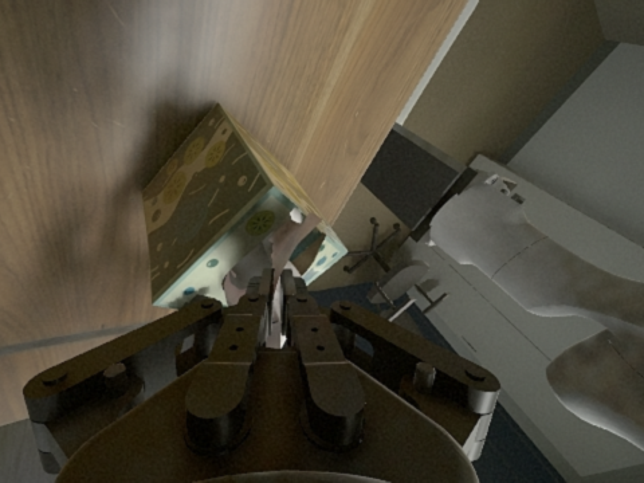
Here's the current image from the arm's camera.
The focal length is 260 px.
The surface at (x=8, y=427): how much farther than the surface at (x=203, y=48), in cm? Round it. Reply in plain English.
The surface at (x=8, y=427) is farther from the camera than the surface at (x=203, y=48) by 84 cm.
Give me the depth of the surface at (x=425, y=395). Report lengths in cm. Round it. Reply in plain English.
The surface at (x=425, y=395) is at a depth of 8 cm.
Depth estimate for the surface at (x=611, y=325), please. Report lengths in cm. Round it. Reply in plain English.
Measured from the camera, the surface at (x=611, y=325) is 39 cm away.
21 cm — is the surface at (x=15, y=396) closer than that to the camera?
No.
Depth reading at the surface at (x=376, y=357), in cm? Round it. Reply in plain English.
From where the picture was taken, the surface at (x=376, y=357) is about 10 cm away.
How far back from the lens is the surface at (x=302, y=342), in cm? Round it. Reply in plain English.
From the viewpoint of this photo, the surface at (x=302, y=342) is 8 cm away.
